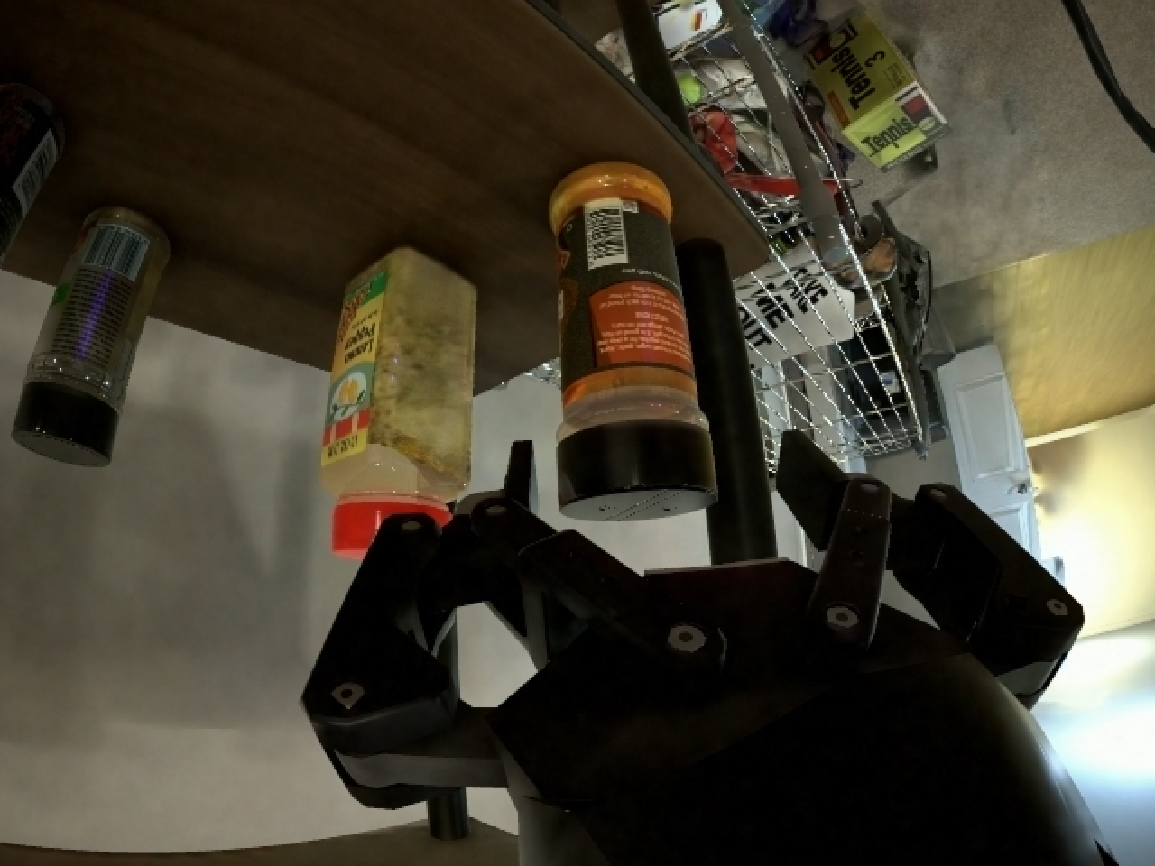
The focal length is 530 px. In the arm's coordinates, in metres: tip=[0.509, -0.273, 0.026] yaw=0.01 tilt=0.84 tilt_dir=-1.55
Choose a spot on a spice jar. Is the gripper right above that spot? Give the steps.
Spice jar: pixel (641, 320)
Spot straight below the gripper: (649, 383)
Gap right in the image ≈ -0.002 m
Gap up in the image ≈ 0.010 m
Image right, in the arm's axes = (cos(yaw), sin(yaw)) = (cos(0.01), sin(0.01)) = (1.000, 0.010)
Image up, in the arm's axes = (-sin(yaw), cos(yaw)) = (-0.010, 1.000)
Move = gap right * image right + gap up * image up = -0.002 * (1.000, 0.010) + 0.010 * (-0.010, 1.000) = (-0.002, 0.010) m
Goal = tip + move = (0.509, -0.273) + (-0.002, 0.010) = (0.507, -0.263) m
Distance to move = sqrt((-0.002)^2 + 0.010^2) = 0.010 m
Lined up (within 0.02 m)? 0.010 < 0.02, so yes
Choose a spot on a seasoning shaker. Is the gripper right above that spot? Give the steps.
Seasoning shaker: pixel (91, 278)
Spot straight below the gripper: (649, 383)
Gap right in the image ≈ -0.241 m
Gap up in the image ≈ 0.033 m
Image right, in the arm's axes = (cos(yaw), sin(yaw)) = (cos(0.01), sin(0.01)) = (1.000, 0.010)
Image up, in the arm's axes = (-sin(yaw), cos(yaw)) = (-0.010, 1.000)
Move = gap right * image right + gap up * image up = -0.241 * (1.000, 0.010) + 0.033 * (-0.010, 1.000) = (-0.241, 0.031) m
Goal = tip + move = (0.509, -0.273) + (-0.241, 0.031) = (0.268, -0.242) m
Distance to move = sqrt((-0.241)^2 + 0.031^2) = 0.243 m
Lined up (within 0.02 m)? 0.243 >= 0.02, so no
